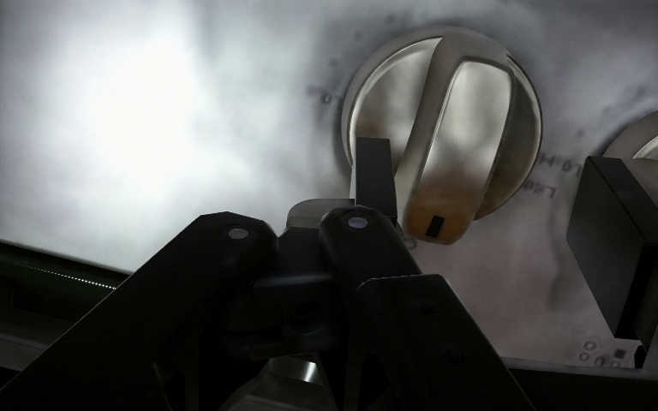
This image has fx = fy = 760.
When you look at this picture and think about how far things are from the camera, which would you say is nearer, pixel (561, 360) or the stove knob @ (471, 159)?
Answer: the stove knob @ (471, 159)
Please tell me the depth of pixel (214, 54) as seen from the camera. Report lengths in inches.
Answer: ~8 inches
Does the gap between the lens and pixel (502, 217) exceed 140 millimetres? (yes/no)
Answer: yes
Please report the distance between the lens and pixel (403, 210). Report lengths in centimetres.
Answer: ~18 centimetres
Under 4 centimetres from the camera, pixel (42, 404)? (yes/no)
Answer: no
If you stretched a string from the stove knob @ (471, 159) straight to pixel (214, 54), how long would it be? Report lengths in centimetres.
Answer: ~8 centimetres
